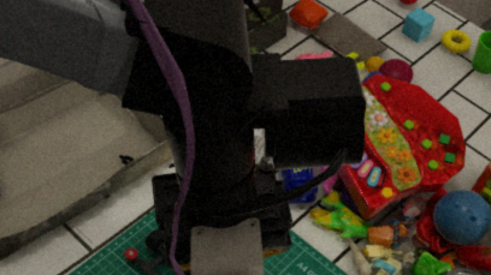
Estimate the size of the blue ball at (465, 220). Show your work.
Real size: about 6.3 cm
Endpoints: (442, 197), (482, 237)
Size in the image = sqrt((482 - 442)^2 + (237 - 197)^2) = 57 px
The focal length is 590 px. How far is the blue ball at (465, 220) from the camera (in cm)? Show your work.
Distance from the camera = focal length * real size / size in the image = 590 * 6.3 / 57 = 65.2 cm
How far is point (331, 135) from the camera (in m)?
0.375
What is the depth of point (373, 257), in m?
0.673
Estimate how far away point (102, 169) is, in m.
0.699
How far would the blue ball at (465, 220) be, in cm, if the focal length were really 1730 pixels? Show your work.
Distance from the camera = focal length * real size / size in the image = 1730 * 6.3 / 57 = 191.2 cm
